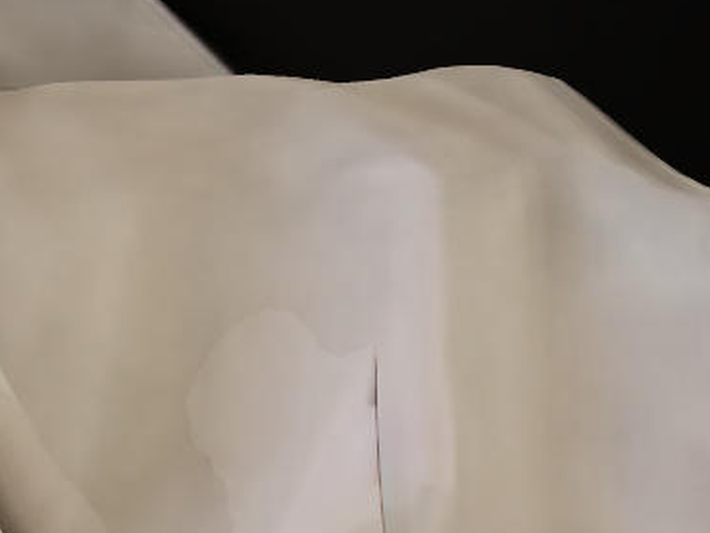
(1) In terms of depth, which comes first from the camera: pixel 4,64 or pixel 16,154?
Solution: pixel 16,154
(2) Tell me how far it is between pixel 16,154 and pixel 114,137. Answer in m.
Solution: 0.018
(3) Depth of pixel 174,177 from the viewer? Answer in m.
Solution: 0.222
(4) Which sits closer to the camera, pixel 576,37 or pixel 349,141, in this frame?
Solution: pixel 349,141
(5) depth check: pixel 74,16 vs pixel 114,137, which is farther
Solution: pixel 74,16
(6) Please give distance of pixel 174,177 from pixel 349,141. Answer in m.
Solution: 0.031
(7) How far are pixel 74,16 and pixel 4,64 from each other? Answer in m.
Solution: 0.019
